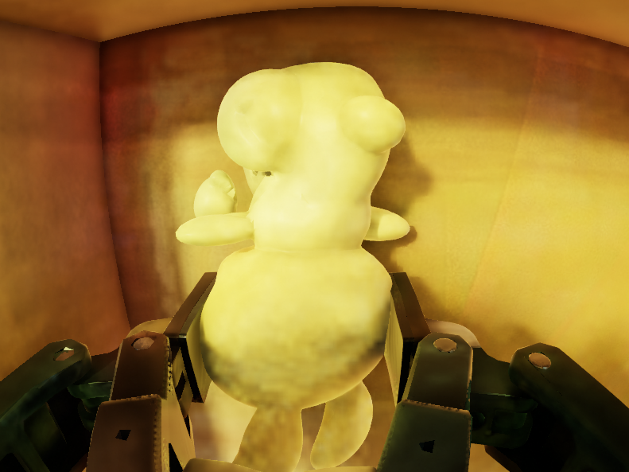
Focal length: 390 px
The distance from the camera to the white bunny figurine at (276, 321) is 83 mm.
Relative to the camera, point (530, 237) sits at a depth of 131 mm.
The estimated distance from the white bunny figurine at (276, 321) to point (191, 341) is 22 mm.
Point (199, 239) sits 84 mm from the camera.
The range from the camera to point (191, 341) is 86 mm.
From where the picture was taken, point (537, 423) is about 71 mm away.
Point (625, 232) is farther from the camera than point (325, 350) by 39 mm.
